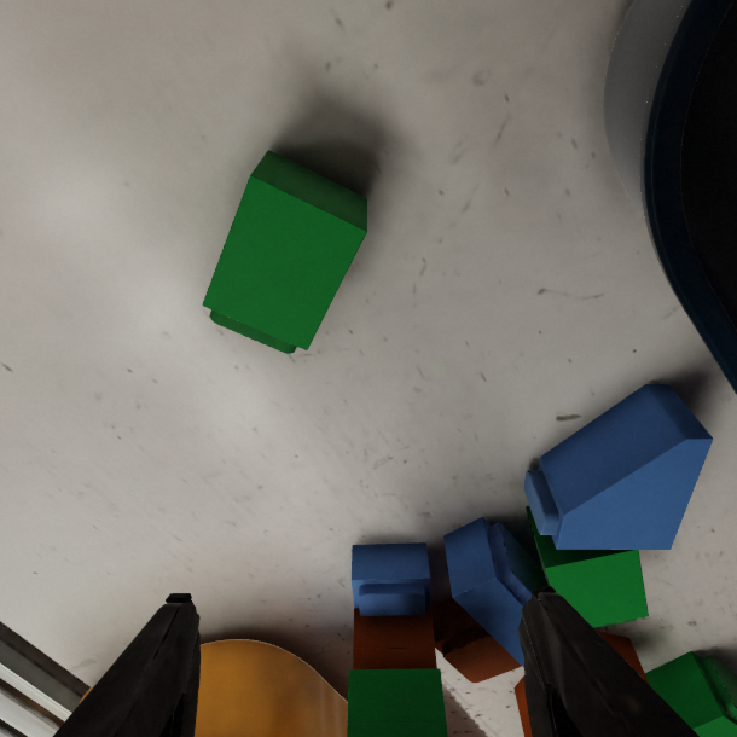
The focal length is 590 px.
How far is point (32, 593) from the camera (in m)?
0.285
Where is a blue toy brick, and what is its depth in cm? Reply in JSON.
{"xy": [601, 469], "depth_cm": 19.7}
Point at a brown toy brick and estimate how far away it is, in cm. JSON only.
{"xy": [389, 636], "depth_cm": 23.5}
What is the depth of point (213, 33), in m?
0.155
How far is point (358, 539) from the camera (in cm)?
25.4
